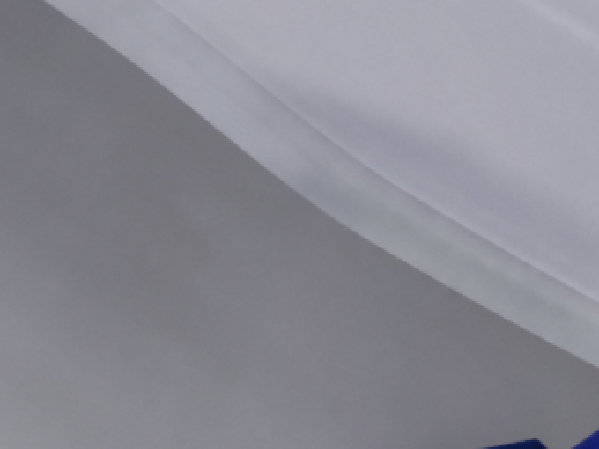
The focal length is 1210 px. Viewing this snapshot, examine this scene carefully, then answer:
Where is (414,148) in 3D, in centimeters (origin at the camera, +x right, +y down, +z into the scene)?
(1.5, -1.0, 15.9)

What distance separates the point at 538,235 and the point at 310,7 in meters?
0.044

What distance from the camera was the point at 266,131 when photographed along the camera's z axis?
15.6cm

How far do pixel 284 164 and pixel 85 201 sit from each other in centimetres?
8.8

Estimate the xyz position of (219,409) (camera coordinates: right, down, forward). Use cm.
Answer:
(-1.5, 3.4, 22.4)

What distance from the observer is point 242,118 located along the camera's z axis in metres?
0.157

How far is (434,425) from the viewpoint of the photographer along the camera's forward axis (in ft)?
0.805

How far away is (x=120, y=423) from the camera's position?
0.213 m

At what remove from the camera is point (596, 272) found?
0.161 metres

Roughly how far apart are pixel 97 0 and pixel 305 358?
10.4cm

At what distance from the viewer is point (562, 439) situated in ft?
0.851

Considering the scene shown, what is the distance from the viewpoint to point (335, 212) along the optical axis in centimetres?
16.0

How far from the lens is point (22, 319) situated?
8.51 inches

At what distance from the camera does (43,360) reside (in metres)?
0.213

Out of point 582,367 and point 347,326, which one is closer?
point 347,326

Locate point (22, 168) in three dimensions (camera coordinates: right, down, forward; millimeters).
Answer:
(-54, -11, 235)
